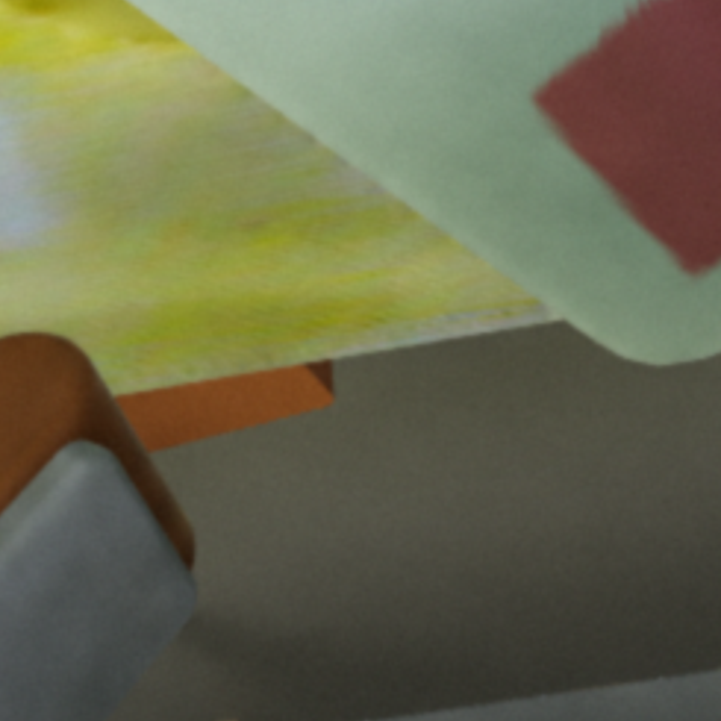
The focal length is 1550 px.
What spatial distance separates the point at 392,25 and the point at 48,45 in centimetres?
3.7

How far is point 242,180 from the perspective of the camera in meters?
0.17

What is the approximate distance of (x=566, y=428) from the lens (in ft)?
6.09

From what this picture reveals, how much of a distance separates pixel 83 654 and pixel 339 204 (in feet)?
0.23

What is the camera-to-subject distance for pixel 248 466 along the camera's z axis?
1.88m

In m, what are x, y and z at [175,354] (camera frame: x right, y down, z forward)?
(-0.024, -0.001, 0.202)

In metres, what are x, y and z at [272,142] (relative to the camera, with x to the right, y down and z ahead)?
(-0.009, -0.023, 0.166)

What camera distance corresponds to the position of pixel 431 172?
15.3 centimetres

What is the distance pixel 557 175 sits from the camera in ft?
0.51

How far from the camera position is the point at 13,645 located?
119 mm

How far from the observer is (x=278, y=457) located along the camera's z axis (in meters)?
1.87

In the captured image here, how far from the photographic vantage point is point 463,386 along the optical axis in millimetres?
1748

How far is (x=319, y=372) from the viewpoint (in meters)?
1.07

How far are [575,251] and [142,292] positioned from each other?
54 mm

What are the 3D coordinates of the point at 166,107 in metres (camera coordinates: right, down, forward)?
(-0.020, -0.026, 0.160)
